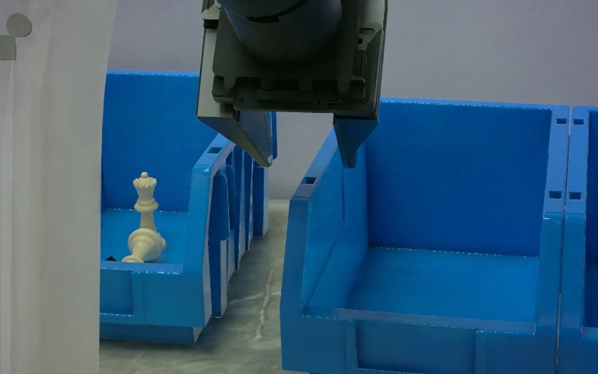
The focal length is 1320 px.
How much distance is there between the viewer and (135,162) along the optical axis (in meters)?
1.010

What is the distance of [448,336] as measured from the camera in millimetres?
717

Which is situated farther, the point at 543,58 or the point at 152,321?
the point at 543,58

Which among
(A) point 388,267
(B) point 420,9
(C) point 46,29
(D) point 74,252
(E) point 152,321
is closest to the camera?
(C) point 46,29

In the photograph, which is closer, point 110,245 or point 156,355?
point 156,355

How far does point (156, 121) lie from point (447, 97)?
230mm

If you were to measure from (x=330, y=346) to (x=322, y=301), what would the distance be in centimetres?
5.9

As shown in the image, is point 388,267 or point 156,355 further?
point 388,267

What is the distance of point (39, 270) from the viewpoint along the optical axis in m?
0.282

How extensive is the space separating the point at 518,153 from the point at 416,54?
15.8 centimetres

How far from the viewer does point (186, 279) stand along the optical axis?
0.783m

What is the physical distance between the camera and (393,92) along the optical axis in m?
1.042

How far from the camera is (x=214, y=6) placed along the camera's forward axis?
714 millimetres

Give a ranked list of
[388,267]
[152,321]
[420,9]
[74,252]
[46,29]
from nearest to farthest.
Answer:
[46,29]
[74,252]
[152,321]
[388,267]
[420,9]

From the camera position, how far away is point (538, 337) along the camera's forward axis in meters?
0.704

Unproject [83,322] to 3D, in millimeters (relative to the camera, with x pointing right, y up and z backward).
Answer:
(-50, -31, -308)

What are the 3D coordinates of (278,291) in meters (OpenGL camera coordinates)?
(-0.014, -0.071, -0.893)

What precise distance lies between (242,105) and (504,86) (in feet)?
1.315

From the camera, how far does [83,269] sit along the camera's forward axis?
30.7 cm

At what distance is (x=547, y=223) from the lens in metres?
0.715

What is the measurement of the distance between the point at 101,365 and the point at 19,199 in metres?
0.536

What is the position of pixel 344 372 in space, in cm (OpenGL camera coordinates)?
(2.5, -10.3, -73.6)

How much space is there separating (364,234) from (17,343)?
66.6 centimetres
